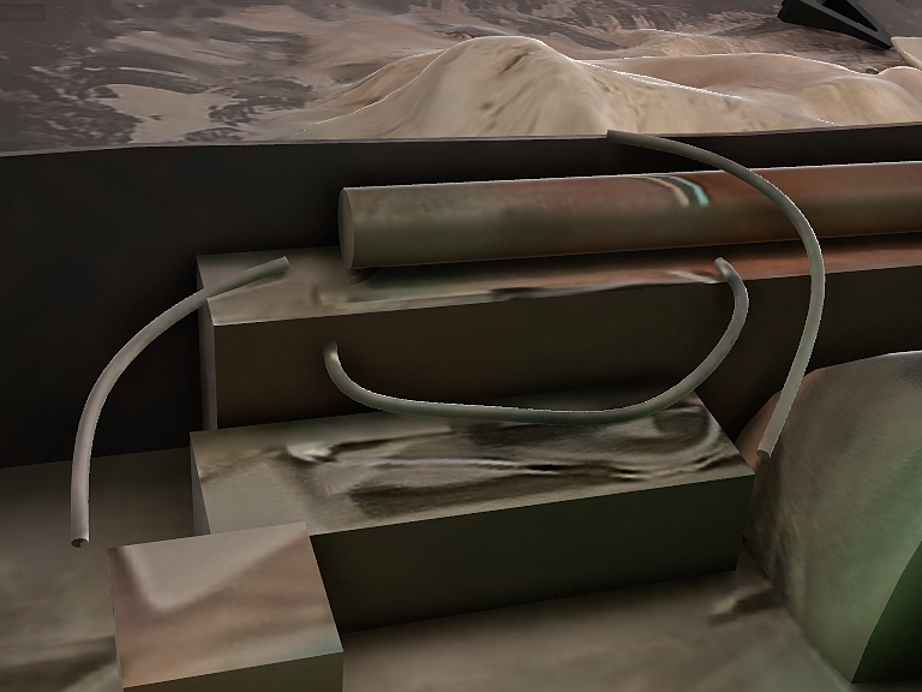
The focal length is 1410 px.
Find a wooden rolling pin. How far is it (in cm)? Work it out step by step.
Location: (652, 219)
Endpoints: (567, 178), (570, 254)
Size in pixels = √((570 - 567)² + (254 - 178)²) = 76 px
Actual size ≈ 2.5 cm
Distance = focal length × actual size / size in pixels = 1410 × 2.5 / 76 = 46.4 cm
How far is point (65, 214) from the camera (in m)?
0.420
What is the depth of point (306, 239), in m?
0.451
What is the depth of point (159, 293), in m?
0.444
